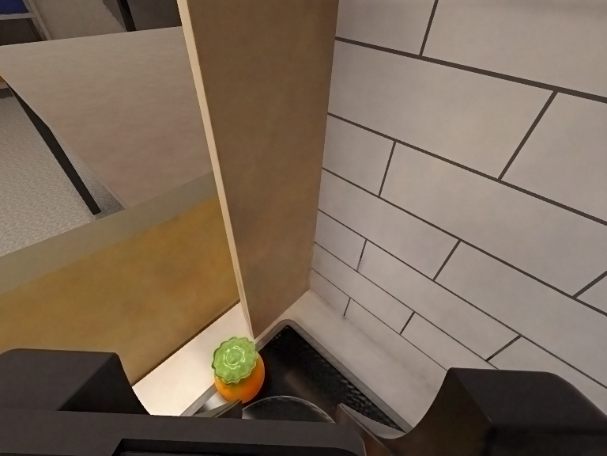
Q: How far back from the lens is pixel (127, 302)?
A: 6.9 inches.
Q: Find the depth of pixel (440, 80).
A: 4.5 inches.
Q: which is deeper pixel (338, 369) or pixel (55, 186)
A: Pixel (55, 186).
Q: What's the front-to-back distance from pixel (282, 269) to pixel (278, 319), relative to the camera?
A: 1.7 inches.
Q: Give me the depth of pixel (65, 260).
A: 5.5 inches.
